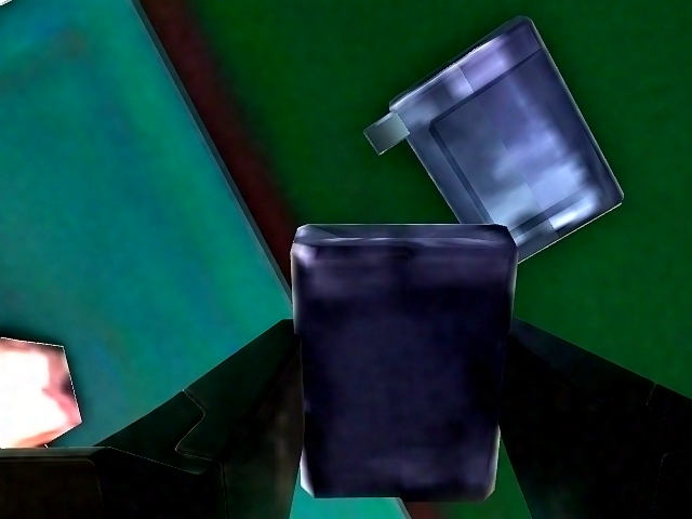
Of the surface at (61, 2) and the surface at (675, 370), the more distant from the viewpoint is the surface at (675, 370).
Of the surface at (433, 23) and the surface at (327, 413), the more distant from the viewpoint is the surface at (433, 23).
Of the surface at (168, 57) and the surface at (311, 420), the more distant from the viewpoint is the surface at (168, 57).
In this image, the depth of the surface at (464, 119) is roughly 14 cm.
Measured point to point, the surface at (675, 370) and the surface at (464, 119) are 10 cm apart.
